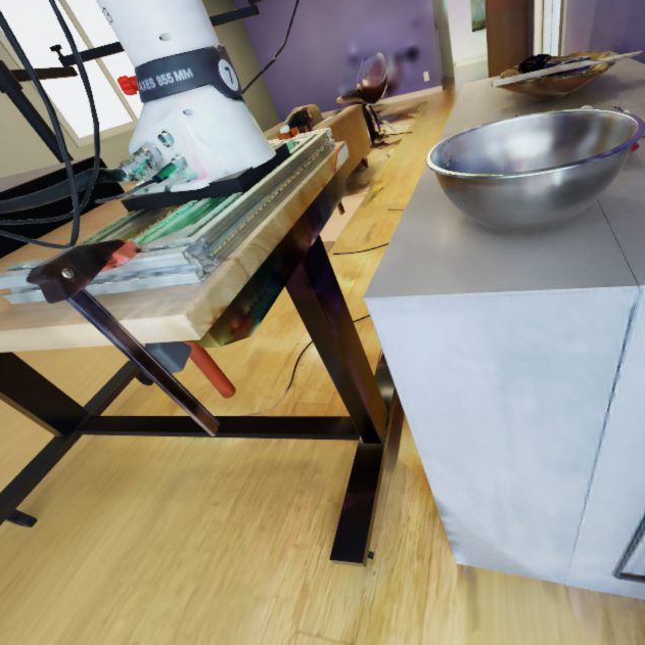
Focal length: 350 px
**From the camera, how far is the brown wooden dish at pixel column 526, row 87?**
63.0 centimetres

**What's the camera's distance to the steel mixing bowl at pixel column 558, row 179?**
24.0 centimetres

**Could you estimate how far the surface at column 611, row 206 is from the camera?**
29.4 centimetres

**Find the depth of the surface at column 465, row 548.**
67.3 centimetres

**Let me know the depth of the surface at column 606, row 289.**
22.4 centimetres

**Is the surface at column 566, row 192 nearer the camera than the surface at column 268, row 260, or is it the reverse?**
the surface at column 566, row 192

